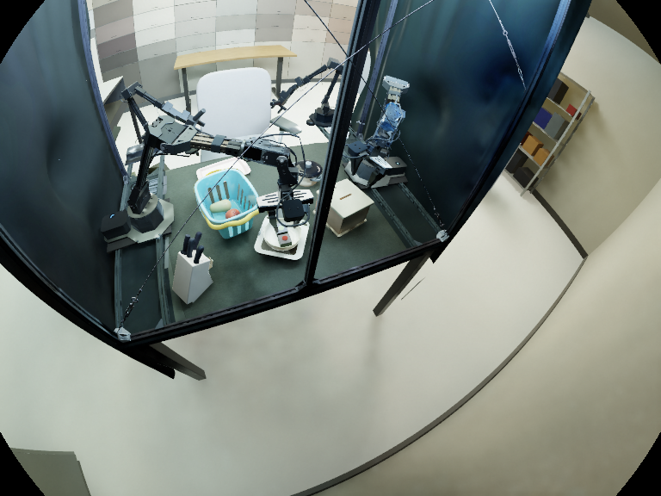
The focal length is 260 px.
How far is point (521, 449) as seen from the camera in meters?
0.44

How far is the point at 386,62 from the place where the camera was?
3.163 feet

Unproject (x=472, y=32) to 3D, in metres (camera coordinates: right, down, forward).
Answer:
(0.468, -0.712, 0.559)

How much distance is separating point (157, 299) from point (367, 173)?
0.93 meters

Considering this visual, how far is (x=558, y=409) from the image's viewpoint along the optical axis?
0.48m

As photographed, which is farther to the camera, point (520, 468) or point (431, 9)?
point (431, 9)

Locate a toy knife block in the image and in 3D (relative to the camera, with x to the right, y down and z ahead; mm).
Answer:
[194,280], at (-366, 87, 636)

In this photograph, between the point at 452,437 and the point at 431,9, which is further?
the point at 452,437

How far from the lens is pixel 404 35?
0.80 meters

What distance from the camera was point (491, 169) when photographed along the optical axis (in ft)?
2.27

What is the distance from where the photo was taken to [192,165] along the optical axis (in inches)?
40.45

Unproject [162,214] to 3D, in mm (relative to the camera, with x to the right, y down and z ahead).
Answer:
(-594, -117, 783)

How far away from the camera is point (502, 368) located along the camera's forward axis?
1.35 m

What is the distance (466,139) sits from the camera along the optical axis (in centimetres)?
75.7

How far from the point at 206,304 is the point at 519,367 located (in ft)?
5.34

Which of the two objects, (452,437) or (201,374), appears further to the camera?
(201,374)

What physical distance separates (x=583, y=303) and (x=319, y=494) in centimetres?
193.4

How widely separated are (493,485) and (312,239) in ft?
2.62

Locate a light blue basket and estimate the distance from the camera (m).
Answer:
[219, 221], 0.709 m
